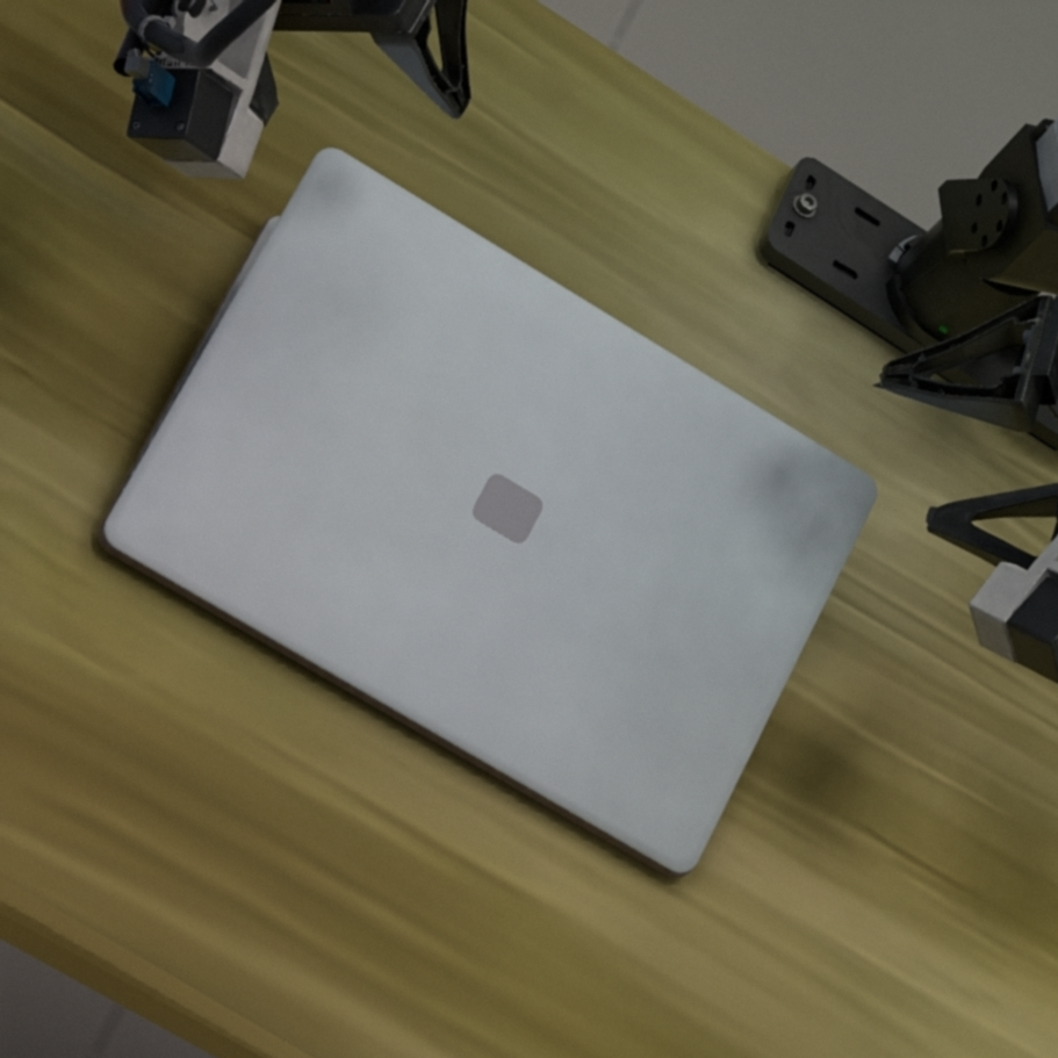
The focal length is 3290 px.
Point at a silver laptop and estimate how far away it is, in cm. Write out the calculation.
Location: (641, 653)
Edges: (201, 337), (788, 677)
Size in pixels = √((788 - 201)² + (677 - 337)²) = 678 px
Actual size ≈ 30.5 cm
Distance from the camera = focal length · actual size / size in pixels = 3290 · 30.5 / 678 = 148.0 cm
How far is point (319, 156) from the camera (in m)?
1.47
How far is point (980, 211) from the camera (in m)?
1.59
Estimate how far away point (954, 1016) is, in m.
1.51
